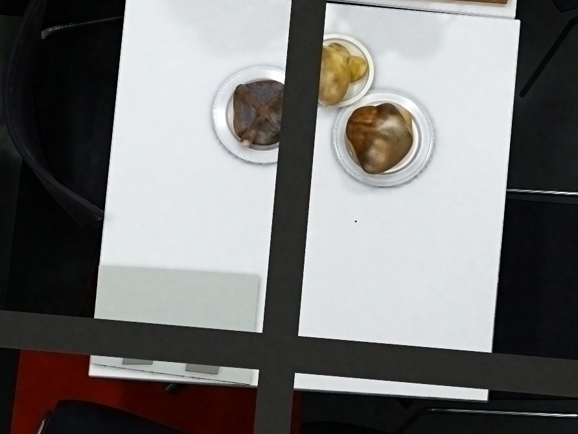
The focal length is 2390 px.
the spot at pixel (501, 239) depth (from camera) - 4.4 metres
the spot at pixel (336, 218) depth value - 4.5 metres
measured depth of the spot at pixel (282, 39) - 4.5 metres
